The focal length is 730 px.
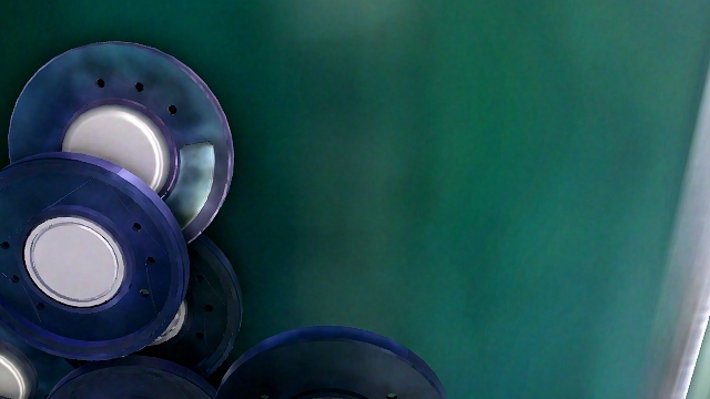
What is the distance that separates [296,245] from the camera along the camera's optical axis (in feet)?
0.453

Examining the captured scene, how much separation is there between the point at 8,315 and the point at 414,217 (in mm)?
73

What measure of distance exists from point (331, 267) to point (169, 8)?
5.5cm

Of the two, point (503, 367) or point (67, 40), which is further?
point (503, 367)

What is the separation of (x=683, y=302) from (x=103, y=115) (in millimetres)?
115

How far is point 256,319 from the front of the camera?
145mm

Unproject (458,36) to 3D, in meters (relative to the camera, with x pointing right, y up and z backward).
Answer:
(0.017, 0.027, -0.122)

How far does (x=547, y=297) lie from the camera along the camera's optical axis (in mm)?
144

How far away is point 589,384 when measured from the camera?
15.4cm

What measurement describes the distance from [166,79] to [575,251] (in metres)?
0.081

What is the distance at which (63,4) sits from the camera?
118 millimetres

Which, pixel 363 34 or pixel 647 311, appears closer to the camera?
pixel 363 34

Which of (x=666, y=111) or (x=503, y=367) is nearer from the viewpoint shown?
(x=666, y=111)

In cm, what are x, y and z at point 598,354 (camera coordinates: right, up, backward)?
(5.0, -3.2, -15.1)

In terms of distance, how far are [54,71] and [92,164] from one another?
1.8 centimetres

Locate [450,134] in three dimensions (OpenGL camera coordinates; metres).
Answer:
(0.017, 0.011, -0.129)

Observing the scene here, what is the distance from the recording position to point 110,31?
0.394ft

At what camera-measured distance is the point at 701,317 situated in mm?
147

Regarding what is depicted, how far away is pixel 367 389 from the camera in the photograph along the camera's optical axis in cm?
10.7

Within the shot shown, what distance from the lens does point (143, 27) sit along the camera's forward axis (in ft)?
0.393

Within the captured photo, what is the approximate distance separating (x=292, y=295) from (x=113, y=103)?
5.0cm
